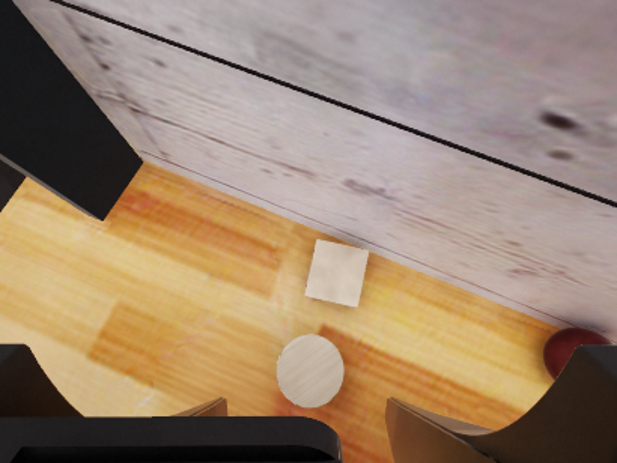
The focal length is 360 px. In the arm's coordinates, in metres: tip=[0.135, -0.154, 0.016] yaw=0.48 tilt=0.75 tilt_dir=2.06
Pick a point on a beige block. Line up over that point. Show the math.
Beige block: pixel (331, 277)
Where the gripper would land: (307, 401)
Gap right in the image ≈ 0.012 m
Gap up in the image ≈ 0.058 m
Image right, in the arm's axes = (cos(yaw), sin(yaw)) = (cos(0.48), sin(0.48)) = (0.887, 0.462)
Image up, in the arm's axes = (-sin(yaw), cos(yaw)) = (-0.462, 0.887)
Move = gap right × image right + gap up × image up = 0.012 × (0.887, 0.462) + 0.058 × (-0.462, 0.887) = (-0.016, 0.057) m
Target = tip + move = (0.135, -0.154) + (-0.016, 0.057) = (0.119, -0.097) m
Length of the move = √((-0.016)² + 0.057²) = 0.059 m
Lined up before moving (within 0.02 m)? 0.059 ≥ 0.02, so no
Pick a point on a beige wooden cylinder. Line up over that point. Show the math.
Beige wooden cylinder: pixel (304, 379)
Where the gripper would land: (307, 401)
Gap right in the image ≈ -0.001 m
Gap up in the image ≈ 0.009 m
Image right, in the arm's axes = (cos(yaw), sin(yaw)) = (cos(0.48), sin(0.48)) = (0.887, 0.462)
Image up, in the arm's axes = (-sin(yaw), cos(yaw)) = (-0.462, 0.887)
Move = gap right × image right + gap up × image up = -0.001 × (0.887, 0.462) + 0.009 × (-0.462, 0.887) = (-0.005, 0.008) m
Target = tip + move = (0.135, -0.154) + (-0.005, 0.008) = (0.130, -0.146) m
Length of the move = √((-0.005)² + 0.008²) = 0.009 m
Lined up before moving (within 0.02 m)? 0.009 < 0.02, so yes
